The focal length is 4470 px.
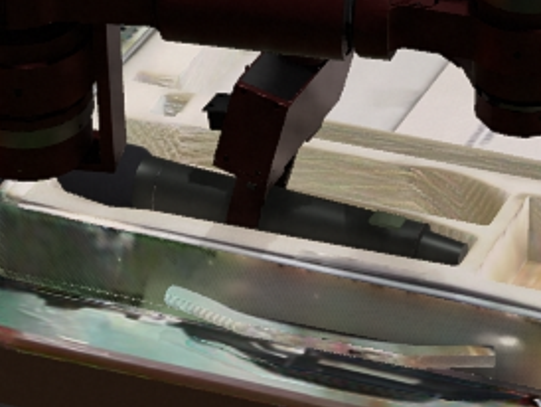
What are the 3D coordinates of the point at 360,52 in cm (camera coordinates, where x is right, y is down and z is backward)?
(5.7, -9.6, -284.6)

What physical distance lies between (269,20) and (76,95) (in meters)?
0.160

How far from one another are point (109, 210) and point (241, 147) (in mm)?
155

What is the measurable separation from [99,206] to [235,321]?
0.154 meters

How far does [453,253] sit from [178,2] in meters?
0.424

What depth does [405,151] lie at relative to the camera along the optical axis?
333.6cm

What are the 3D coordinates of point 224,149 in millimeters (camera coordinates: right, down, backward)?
(-33, -38, -3146)

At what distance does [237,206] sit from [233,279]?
54 mm

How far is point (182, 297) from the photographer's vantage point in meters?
3.197

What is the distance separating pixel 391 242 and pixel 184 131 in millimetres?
238

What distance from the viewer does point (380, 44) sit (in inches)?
111.59

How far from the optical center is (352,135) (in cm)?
334.8

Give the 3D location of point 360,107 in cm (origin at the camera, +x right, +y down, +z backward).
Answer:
(7.0, -7.5, -348.2)

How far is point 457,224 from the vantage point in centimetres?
322.4

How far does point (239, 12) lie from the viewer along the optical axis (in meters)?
2.839

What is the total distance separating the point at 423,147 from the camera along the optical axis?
332.7 cm

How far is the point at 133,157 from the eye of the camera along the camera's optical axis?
3.262m

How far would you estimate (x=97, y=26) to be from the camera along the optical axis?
9.494 feet
